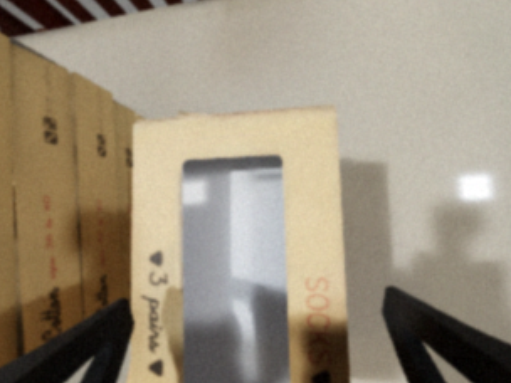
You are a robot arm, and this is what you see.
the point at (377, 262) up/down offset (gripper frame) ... 0.067 m down
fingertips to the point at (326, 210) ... 0.029 m right; 0.032 m up; 0.018 m forward
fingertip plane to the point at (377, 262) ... 0.113 m
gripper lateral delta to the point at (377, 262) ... 0.107 m right
